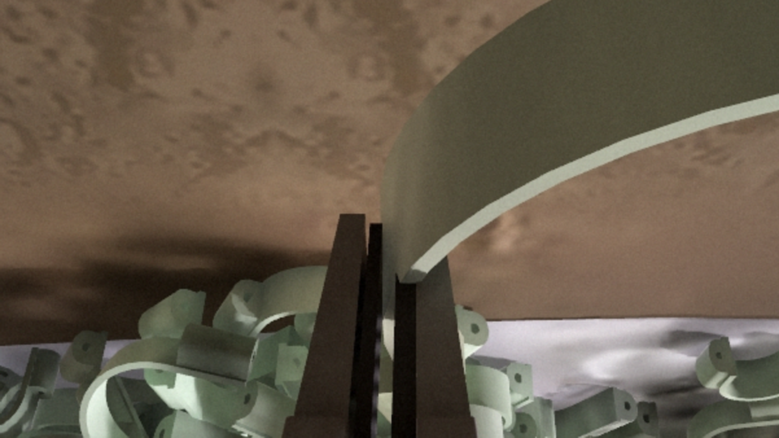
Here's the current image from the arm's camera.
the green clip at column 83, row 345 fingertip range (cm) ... 30.8
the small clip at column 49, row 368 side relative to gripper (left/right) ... left
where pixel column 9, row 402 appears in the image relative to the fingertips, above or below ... below
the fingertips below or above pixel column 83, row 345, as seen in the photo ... above
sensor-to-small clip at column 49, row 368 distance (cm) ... 41.8
